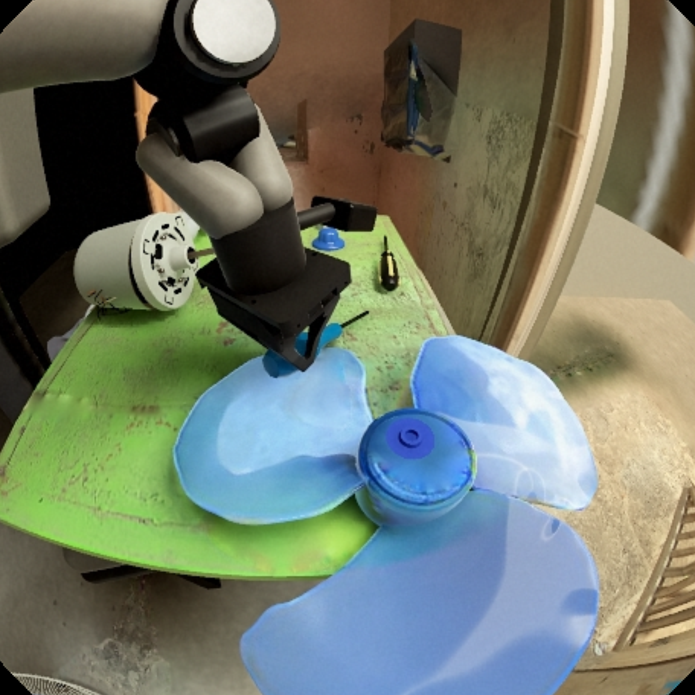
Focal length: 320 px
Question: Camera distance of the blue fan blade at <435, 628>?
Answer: 119mm

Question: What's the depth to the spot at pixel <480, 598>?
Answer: 127mm

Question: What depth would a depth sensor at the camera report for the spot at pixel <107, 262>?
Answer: 290mm

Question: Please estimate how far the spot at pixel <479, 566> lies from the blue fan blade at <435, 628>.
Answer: 43mm

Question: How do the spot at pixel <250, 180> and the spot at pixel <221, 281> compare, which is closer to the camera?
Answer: the spot at pixel <250, 180>

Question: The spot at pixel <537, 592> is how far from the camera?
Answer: 120mm

